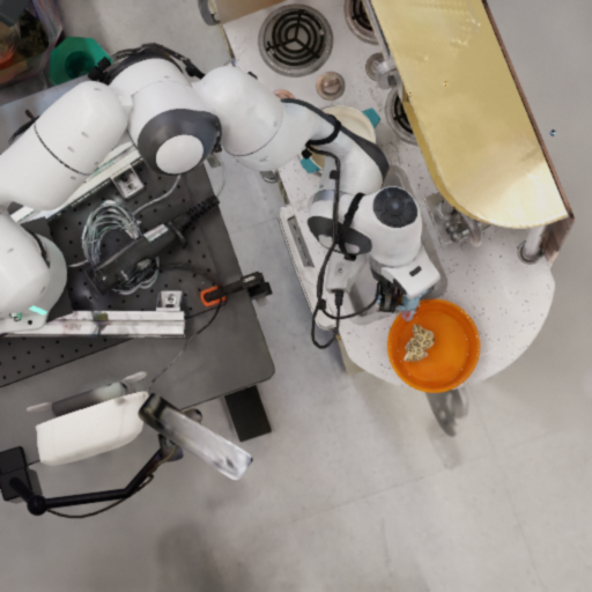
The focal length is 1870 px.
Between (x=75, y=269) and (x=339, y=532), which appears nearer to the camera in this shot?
(x=75, y=269)

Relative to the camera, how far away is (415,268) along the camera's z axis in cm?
299.6

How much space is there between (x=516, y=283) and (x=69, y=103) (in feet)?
3.268

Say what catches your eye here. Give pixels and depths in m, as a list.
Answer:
- spotted beige plush (415, 346): 3.254 m
- black cylinder (126, 263): 3.074 m
- white rounded box (112, 412): 2.944 m

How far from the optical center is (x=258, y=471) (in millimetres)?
3834

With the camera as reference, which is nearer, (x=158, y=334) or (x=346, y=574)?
(x=158, y=334)

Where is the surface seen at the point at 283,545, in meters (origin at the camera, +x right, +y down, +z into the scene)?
(-0.025, 0.506, 3.807)

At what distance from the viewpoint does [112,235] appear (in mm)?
3135

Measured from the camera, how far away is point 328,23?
3.385 meters

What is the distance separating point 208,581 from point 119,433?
929 mm

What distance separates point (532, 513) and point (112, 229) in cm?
117.4

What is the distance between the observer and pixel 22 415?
310.7cm

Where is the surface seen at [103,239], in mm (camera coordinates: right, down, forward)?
(-322, -94, 3134)

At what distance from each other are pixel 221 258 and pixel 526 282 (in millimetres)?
557

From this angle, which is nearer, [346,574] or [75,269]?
[75,269]

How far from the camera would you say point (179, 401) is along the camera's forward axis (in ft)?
10.159

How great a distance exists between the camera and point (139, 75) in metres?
2.692

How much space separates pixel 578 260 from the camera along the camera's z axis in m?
3.870
